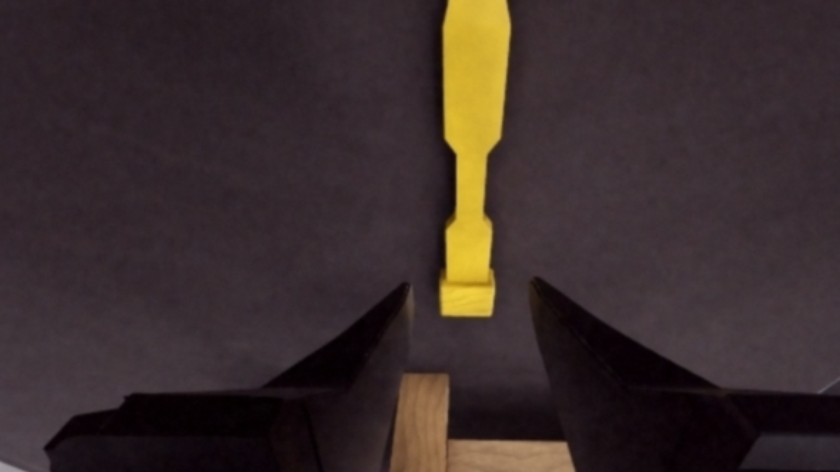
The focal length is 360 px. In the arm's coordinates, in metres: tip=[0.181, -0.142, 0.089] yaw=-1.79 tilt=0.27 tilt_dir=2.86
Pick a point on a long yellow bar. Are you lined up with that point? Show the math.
Long yellow bar: at (474, 86)
Where the gripper would land: (465, 241)
Gap right in the picture ≈ 0.001 m
Gap up in the picture ≈ 0.058 m
Picture right, in the arm's axes = (cos(yaw), sin(yaw)) = (cos(-1.79), sin(-1.79)) = (-0.217, -0.976)
Picture up, in the arm's axes = (-sin(yaw), cos(yaw)) = (0.976, -0.217)
Move = gap right * picture right + gap up * picture up = 0.001 * (-0.217, -0.976) + 0.058 * (0.976, -0.217) = (0.056, -0.014) m
Goal = tip + move = (0.181, -0.142) + (0.056, -0.014) = (0.237, -0.156) m
Length of the move = sqrt(0.056^2 + (-0.014)^2) = 0.058 m
Lined up (within 0.02 m)? 0.058 >= 0.02, so no
